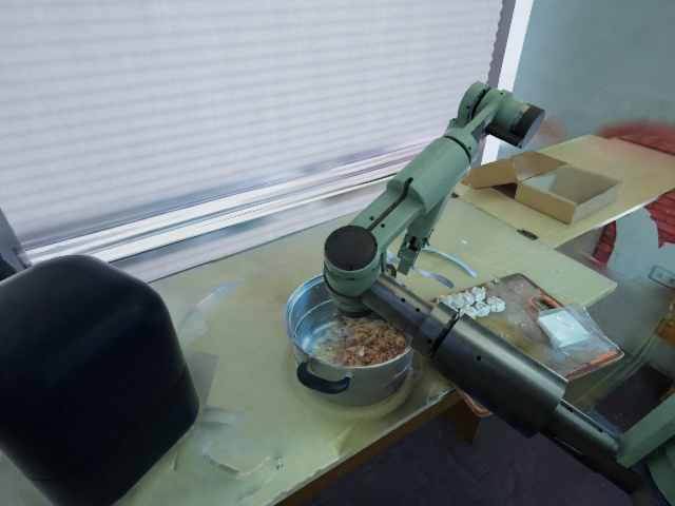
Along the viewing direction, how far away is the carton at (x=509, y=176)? 141.4 centimeters or so.
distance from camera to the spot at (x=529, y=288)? Depth: 100.5 centimeters.
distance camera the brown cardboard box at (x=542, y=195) 131.1 centimeters.
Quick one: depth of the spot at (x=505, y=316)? That's 92.4 centimeters.
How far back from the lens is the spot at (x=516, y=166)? I'd estimate 148.7 centimeters.
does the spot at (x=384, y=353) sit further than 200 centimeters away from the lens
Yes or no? No
